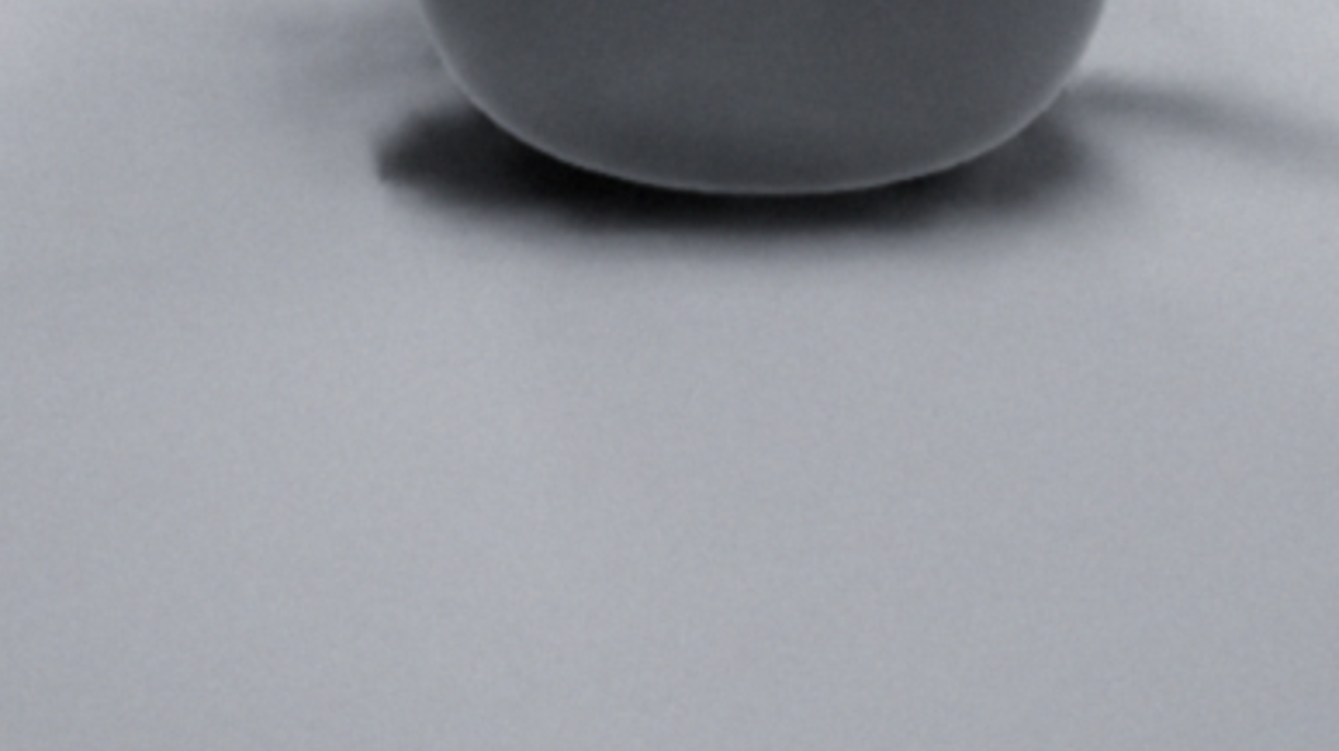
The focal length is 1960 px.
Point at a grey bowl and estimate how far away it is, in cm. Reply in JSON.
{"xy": [828, 19], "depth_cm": 38.2}
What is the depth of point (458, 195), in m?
0.430
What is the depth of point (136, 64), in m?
0.559
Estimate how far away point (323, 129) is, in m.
0.487
